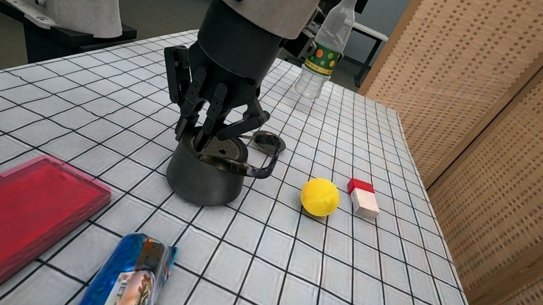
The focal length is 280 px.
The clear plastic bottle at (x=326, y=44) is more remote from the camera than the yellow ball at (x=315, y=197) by 0.201 m.
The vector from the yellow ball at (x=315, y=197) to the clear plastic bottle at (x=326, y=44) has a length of 0.342 m.
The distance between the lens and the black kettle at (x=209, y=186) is 0.306 m.
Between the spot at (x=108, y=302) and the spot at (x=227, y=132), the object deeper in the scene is the spot at (x=227, y=132).
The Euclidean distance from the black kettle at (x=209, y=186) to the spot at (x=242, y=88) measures 0.113 m.
